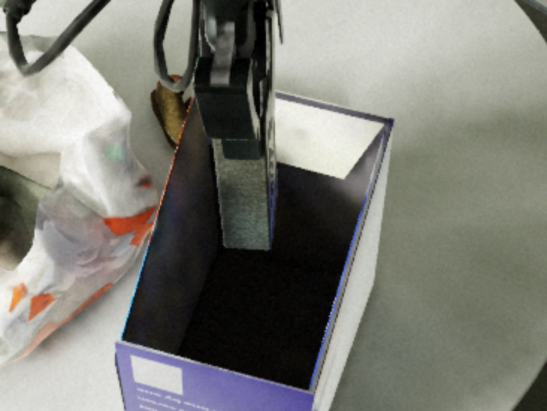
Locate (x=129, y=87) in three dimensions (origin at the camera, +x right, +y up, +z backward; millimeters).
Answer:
(-151, 123, -1148)

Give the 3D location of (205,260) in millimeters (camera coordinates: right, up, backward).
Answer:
(-61, -50, -983)

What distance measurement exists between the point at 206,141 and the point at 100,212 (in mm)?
152

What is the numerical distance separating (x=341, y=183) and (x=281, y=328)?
156mm

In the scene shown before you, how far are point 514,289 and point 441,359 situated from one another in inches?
4.00

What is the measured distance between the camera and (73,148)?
3.270 feet

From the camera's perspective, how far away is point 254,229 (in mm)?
699

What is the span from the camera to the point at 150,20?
47.56 inches

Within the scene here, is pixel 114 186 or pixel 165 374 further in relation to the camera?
pixel 114 186

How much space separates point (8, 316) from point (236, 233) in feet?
0.910

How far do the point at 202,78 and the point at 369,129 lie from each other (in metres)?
0.301

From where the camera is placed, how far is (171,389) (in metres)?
0.740

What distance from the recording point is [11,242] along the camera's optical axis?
100.9 cm

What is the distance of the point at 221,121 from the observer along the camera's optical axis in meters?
0.568

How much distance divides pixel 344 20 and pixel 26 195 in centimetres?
40.5

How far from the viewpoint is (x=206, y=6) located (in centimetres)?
54.1

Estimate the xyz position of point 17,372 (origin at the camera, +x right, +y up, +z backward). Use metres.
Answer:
(-0.224, -0.146, -0.948)

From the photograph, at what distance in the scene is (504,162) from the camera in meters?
1.078

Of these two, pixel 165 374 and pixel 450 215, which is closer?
pixel 165 374

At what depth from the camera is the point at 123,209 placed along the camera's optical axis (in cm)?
99.6
